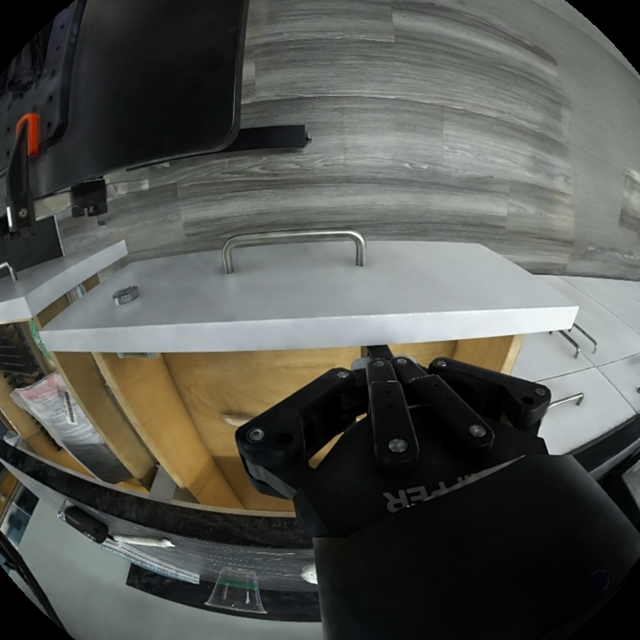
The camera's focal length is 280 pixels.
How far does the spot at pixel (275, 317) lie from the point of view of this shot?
14.0 centimeters, roughly.
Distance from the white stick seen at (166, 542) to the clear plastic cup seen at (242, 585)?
15.1 centimeters or so.
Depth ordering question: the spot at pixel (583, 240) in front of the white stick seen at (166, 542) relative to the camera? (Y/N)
N
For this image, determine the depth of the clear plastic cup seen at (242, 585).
Its depth is about 26.3 centimeters.
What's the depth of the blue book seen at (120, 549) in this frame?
Maybe 30.1 centimeters.
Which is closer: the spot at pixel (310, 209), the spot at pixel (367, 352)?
The spot at pixel (367, 352) is closer.
